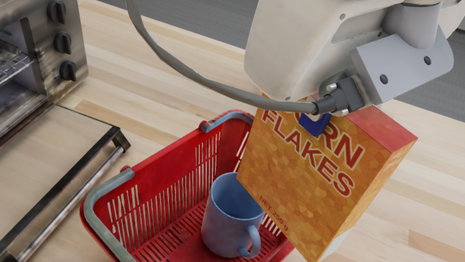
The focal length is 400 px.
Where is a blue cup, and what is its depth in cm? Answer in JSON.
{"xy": [235, 205], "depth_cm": 60.7}
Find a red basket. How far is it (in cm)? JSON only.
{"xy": [158, 170], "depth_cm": 53.1}
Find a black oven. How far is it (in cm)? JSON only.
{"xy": [7, 144], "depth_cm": 64.3}
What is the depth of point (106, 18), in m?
1.023
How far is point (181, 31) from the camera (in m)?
1.019
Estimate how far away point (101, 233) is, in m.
0.418
